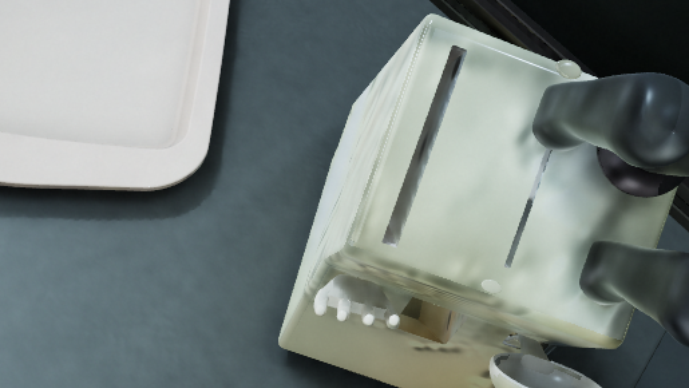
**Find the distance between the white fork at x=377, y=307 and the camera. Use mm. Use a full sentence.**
As far as I can tell, the white fork at x=377, y=307 is 208 mm from the camera.

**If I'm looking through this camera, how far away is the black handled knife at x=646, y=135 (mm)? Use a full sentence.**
The distance between the lens and the black handled knife at x=646, y=135 is 136 mm.

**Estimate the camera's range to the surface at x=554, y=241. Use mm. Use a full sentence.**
From the viewpoint of this photo, the surface at x=554, y=241 is 190 mm away.

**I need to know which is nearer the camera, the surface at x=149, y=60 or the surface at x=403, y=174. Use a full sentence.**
In the comparison between the surface at x=149, y=60 and the surface at x=403, y=174, the closer to the camera is the surface at x=403, y=174.

